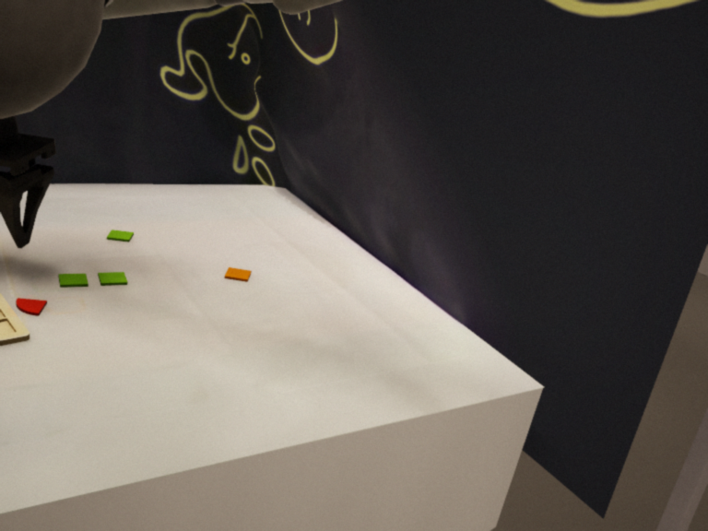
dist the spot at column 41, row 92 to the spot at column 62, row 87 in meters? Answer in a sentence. I get 0.009 m.
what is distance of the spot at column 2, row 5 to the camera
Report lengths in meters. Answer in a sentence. The spot at column 2, row 5 sits about 0.169 m away.
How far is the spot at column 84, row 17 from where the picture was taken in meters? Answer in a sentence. It's 0.192 m away.
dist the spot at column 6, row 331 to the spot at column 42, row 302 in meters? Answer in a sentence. It's about 0.058 m.
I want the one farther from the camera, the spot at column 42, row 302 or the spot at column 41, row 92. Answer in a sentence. That's the spot at column 42, row 302.
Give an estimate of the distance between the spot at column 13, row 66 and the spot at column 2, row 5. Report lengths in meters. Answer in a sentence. It's about 0.016 m.
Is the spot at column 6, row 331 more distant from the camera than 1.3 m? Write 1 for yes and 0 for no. 0
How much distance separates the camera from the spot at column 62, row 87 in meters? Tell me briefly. About 0.204 m from the camera.
